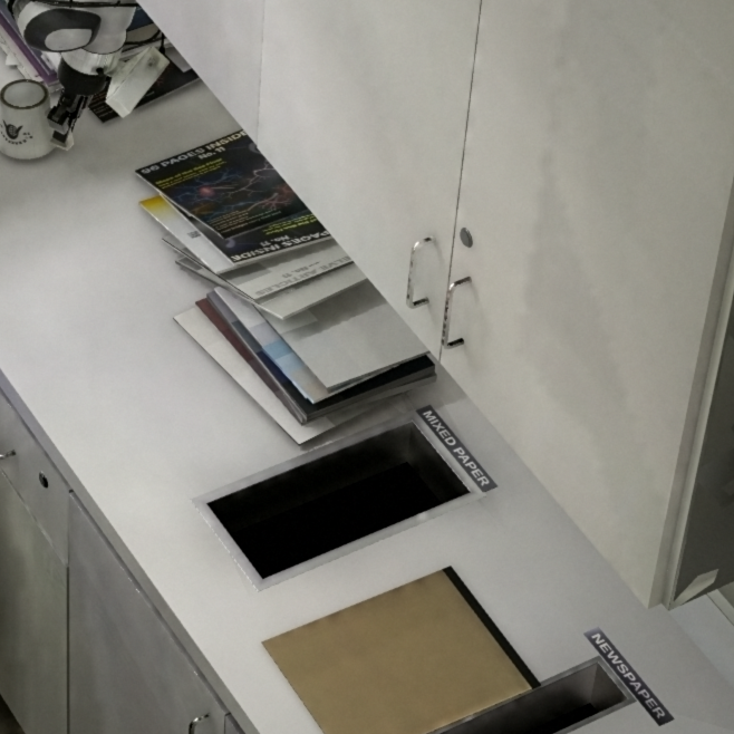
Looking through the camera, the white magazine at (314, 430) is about 4.28 m away.
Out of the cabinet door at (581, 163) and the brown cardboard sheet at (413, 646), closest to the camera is the cabinet door.
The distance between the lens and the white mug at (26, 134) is 4.61 m.
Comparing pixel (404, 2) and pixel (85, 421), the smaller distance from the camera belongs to pixel (404, 2).
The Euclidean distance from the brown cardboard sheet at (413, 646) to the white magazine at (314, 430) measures 0.40 m.
